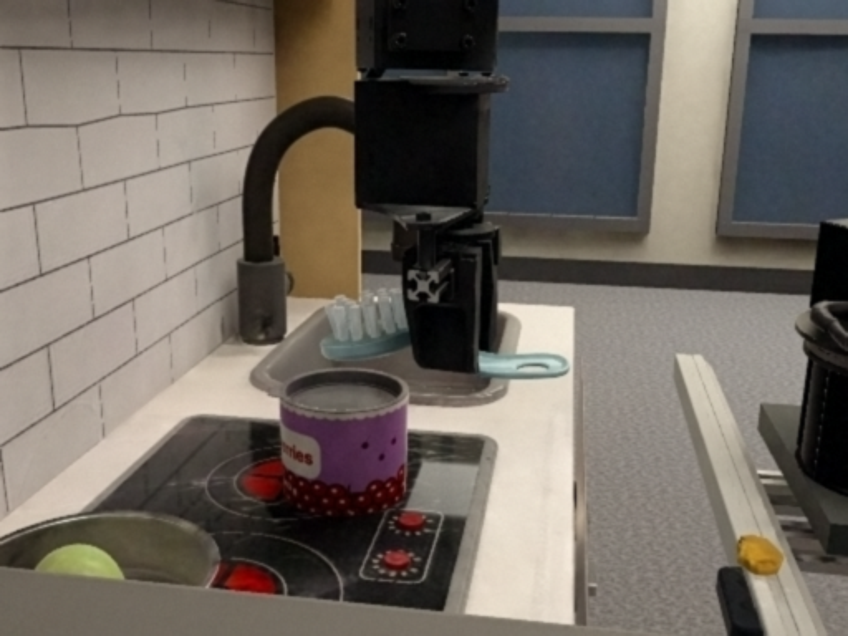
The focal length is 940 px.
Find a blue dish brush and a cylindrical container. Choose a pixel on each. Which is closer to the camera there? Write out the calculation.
Blue dish brush: at (393, 340), depth ≈ 35.7 cm
Cylindrical container: at (351, 471), depth ≈ 45.1 cm
Depths: 35.7 < 45.1
Closer: blue dish brush
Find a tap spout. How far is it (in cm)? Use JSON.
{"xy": [252, 189], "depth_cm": 71.3}
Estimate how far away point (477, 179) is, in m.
0.34
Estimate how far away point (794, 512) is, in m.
0.55
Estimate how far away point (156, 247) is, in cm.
61.6
